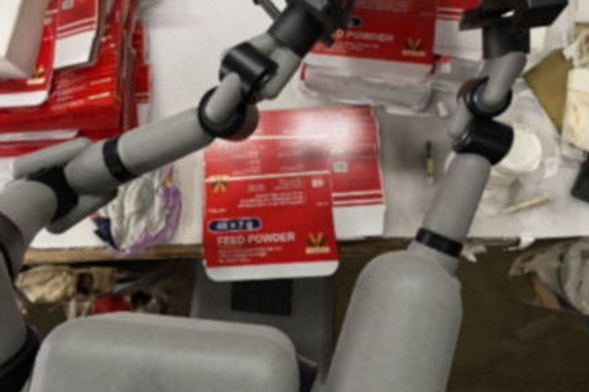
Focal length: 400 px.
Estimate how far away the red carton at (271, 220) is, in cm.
71.2
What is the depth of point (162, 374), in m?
0.278
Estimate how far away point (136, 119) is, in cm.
82.4
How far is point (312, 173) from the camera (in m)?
0.741
